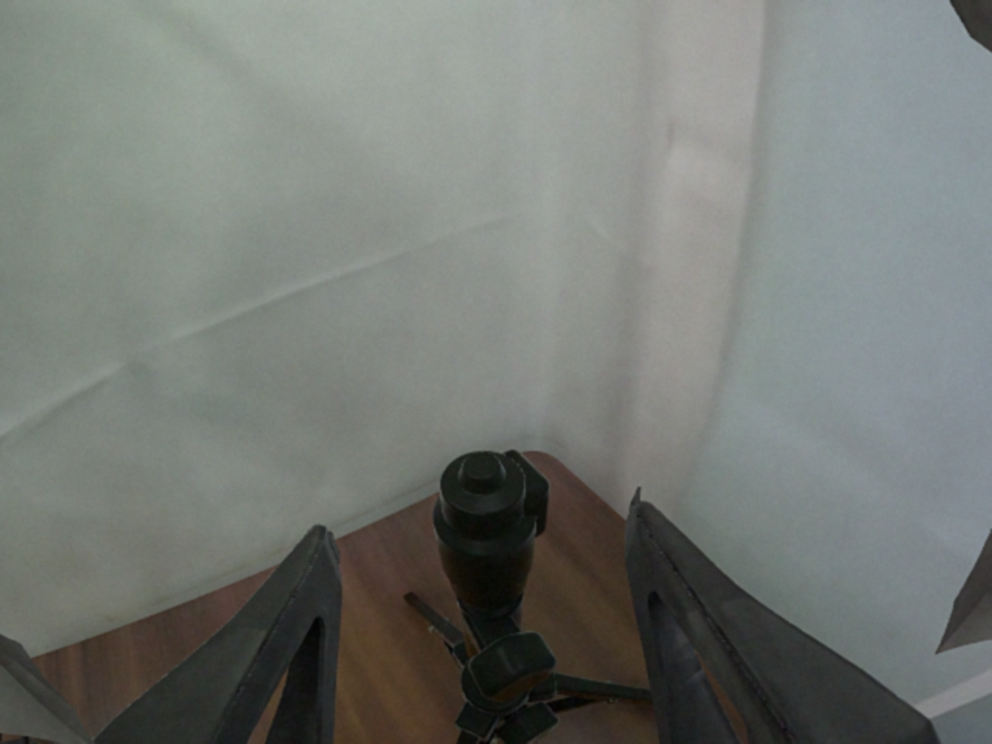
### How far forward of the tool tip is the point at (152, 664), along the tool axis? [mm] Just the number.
20

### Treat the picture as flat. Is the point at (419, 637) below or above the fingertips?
below

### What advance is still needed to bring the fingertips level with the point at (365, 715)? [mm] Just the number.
9

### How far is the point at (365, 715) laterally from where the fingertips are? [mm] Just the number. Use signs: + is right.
-64

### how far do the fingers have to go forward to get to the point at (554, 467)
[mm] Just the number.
182

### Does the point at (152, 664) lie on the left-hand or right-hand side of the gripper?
left

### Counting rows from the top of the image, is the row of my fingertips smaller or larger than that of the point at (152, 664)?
smaller

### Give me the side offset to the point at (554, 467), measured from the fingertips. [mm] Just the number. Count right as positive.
55

